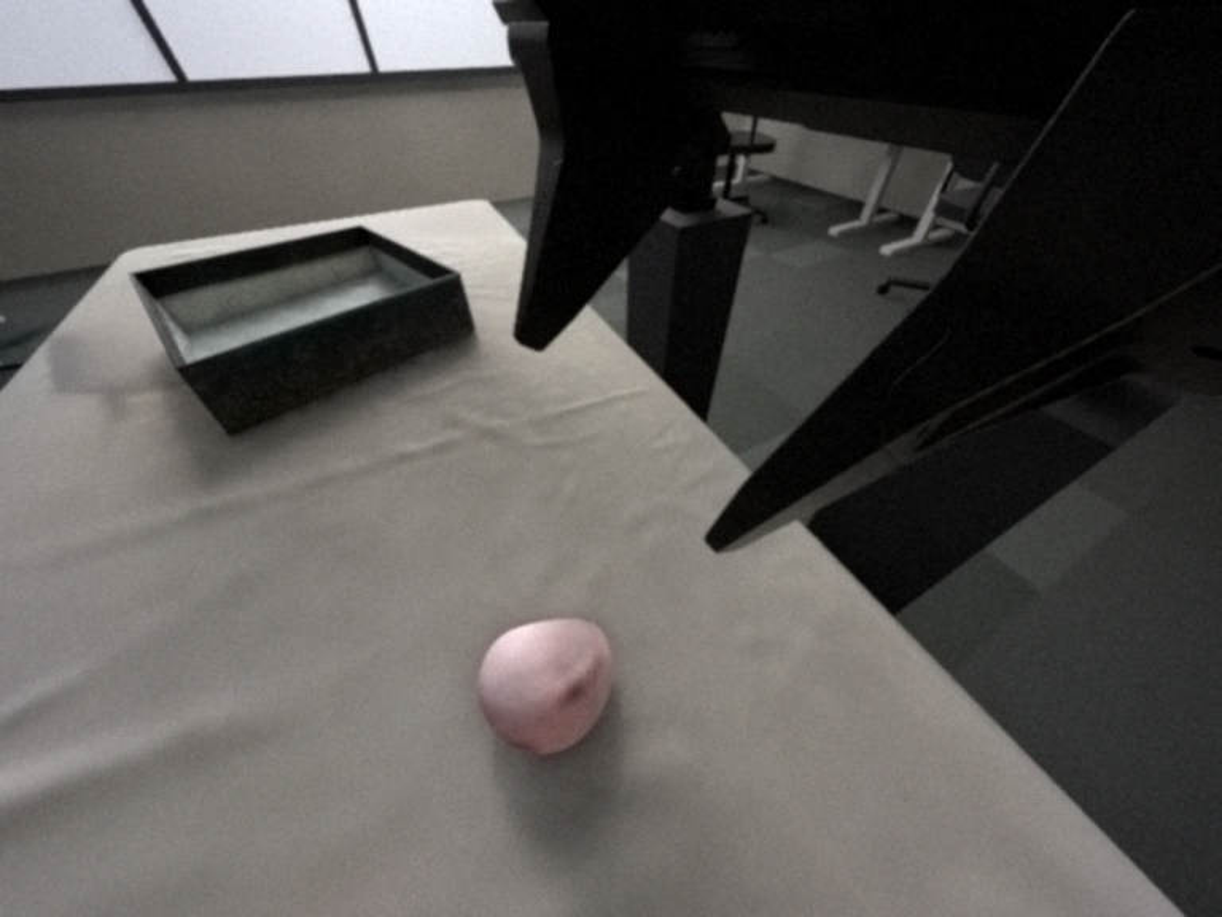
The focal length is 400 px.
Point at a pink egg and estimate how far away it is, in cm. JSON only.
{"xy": [552, 704], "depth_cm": 17.4}
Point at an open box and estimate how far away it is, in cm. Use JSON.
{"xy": [221, 335], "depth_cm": 48.3}
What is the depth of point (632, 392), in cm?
40.5
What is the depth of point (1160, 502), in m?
1.192
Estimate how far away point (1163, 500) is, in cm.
119.6
